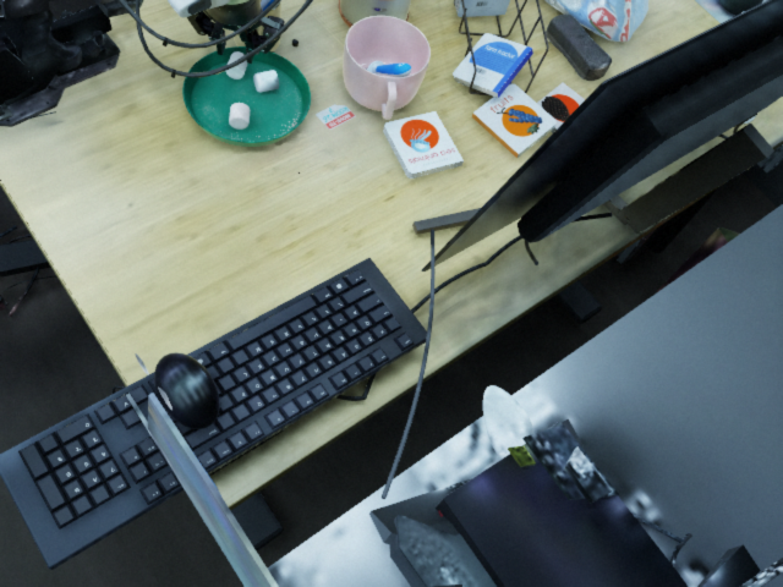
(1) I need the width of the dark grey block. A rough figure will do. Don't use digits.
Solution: Five centimetres
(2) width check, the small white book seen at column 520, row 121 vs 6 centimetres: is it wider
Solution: Yes
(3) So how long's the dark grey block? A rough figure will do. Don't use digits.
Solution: Thirteen centimetres
